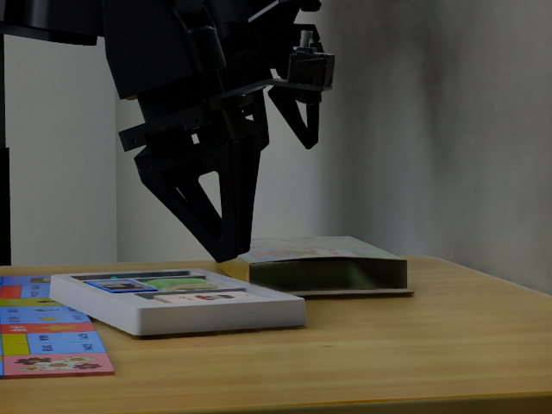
| the white game tray at pixel <194, 319> depth | 909 millimetres. |
| the spot at pixel <357, 360> or the spot at pixel <343, 116> farther away | The spot at pixel <343, 116>. |
| the spot at pixel <443, 159> depth (from camera) | 1330 millimetres. |
